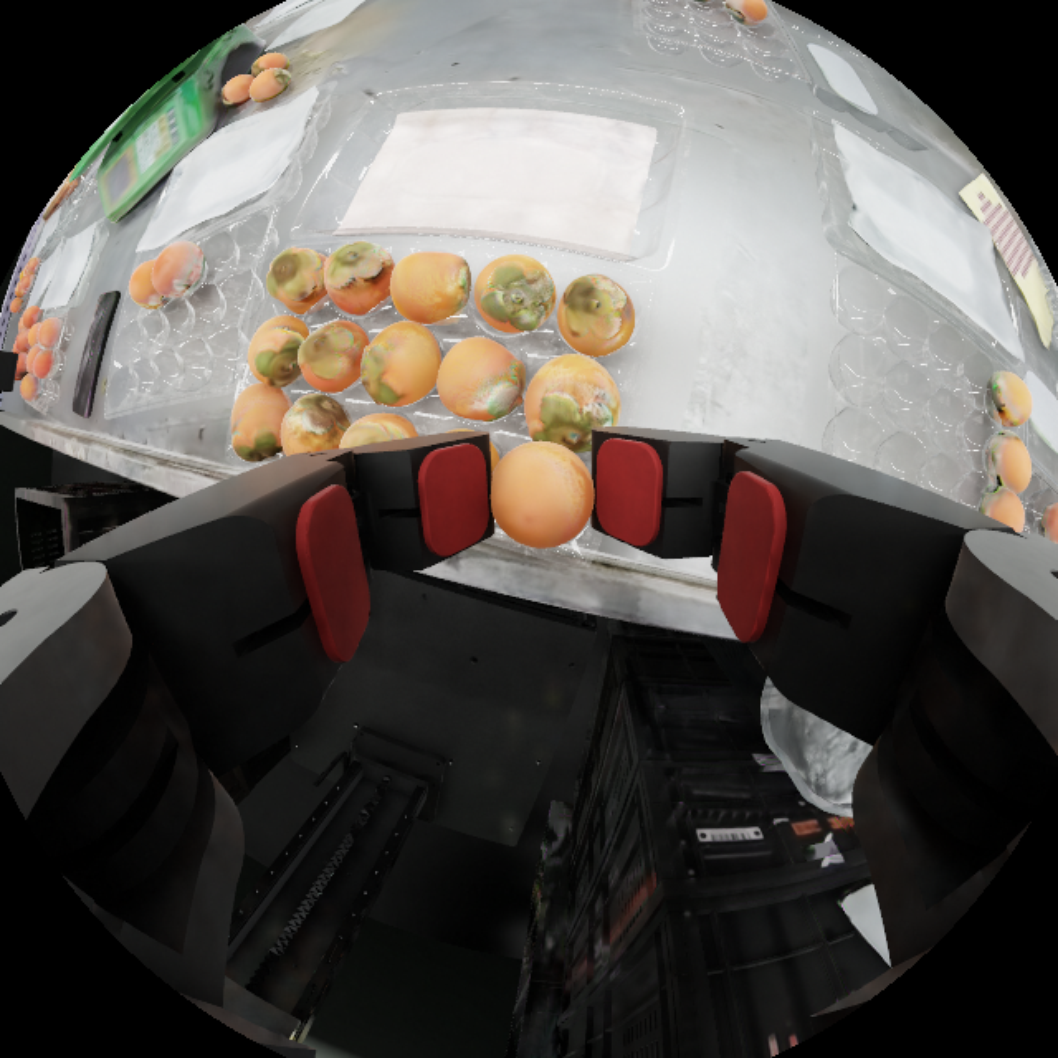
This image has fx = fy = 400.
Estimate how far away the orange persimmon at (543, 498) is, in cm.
14.2
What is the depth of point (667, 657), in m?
0.757
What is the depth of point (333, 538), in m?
0.072
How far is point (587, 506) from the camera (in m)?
0.139
